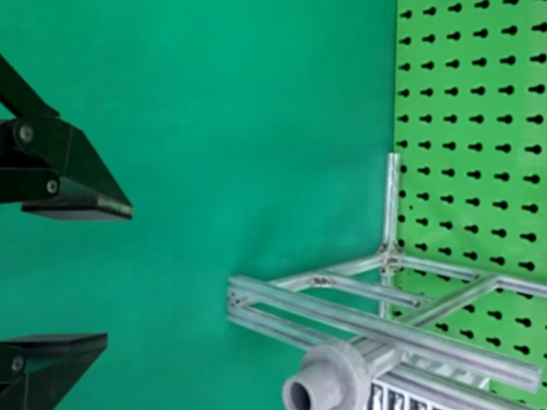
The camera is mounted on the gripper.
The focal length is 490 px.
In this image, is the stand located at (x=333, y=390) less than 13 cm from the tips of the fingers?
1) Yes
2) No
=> 2
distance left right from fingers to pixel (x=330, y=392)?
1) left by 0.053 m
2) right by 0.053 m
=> 2
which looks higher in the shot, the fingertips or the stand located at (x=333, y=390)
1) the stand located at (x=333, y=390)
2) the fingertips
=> 2
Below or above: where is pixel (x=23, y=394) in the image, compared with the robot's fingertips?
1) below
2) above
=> 1
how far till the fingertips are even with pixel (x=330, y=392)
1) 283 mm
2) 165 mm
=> 1
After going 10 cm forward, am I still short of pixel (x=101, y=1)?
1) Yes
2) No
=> 1
